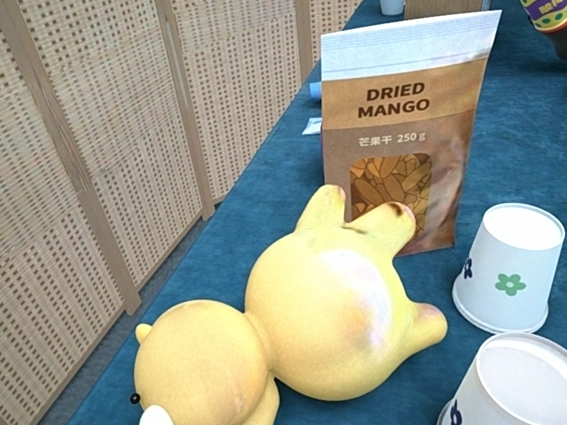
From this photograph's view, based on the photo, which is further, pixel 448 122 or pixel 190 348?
pixel 448 122

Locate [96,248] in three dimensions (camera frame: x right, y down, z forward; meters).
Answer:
(-0.521, 0.100, 1.180)

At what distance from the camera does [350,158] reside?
371 millimetres

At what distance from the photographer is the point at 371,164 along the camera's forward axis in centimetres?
37.2

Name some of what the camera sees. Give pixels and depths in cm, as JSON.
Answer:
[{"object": "yellow plush toy", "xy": [319, 316], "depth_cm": 26.8}, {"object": "white paper cup", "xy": [497, 288], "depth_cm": 33.8}]

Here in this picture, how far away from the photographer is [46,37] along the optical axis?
0.930 m

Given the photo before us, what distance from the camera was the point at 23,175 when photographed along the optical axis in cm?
93.0

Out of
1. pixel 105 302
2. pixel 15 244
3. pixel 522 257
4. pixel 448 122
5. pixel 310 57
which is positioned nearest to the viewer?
pixel 522 257

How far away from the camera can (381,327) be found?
10.80 inches

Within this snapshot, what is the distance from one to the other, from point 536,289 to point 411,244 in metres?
0.123

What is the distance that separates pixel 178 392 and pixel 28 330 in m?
0.942

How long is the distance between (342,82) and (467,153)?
14.0cm

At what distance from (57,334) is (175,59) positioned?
88.1cm

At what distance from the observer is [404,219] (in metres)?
0.316

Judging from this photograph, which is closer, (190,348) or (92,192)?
(190,348)

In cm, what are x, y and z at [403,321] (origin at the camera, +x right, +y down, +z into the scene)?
(8.1, 7.4, 29.1)

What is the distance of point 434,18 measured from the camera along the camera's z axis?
306 millimetres

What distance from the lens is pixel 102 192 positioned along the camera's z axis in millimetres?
1166
